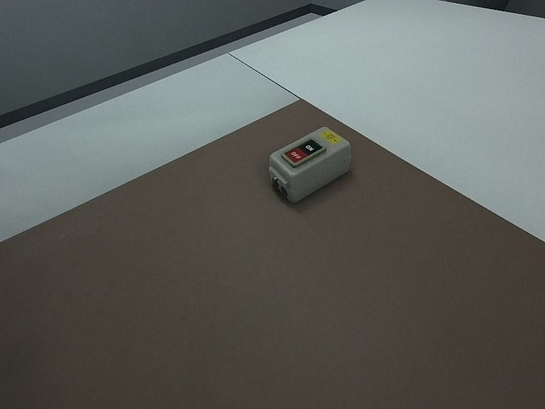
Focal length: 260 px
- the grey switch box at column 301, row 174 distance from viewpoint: 0.324 m.
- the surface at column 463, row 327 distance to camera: 0.238 m.
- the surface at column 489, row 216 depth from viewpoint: 0.301 m.
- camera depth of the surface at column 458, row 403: 0.206 m.
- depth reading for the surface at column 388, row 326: 0.247 m.
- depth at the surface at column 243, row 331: 0.259 m.
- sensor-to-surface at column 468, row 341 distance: 0.231 m.
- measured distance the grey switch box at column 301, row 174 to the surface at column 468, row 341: 0.230 m.
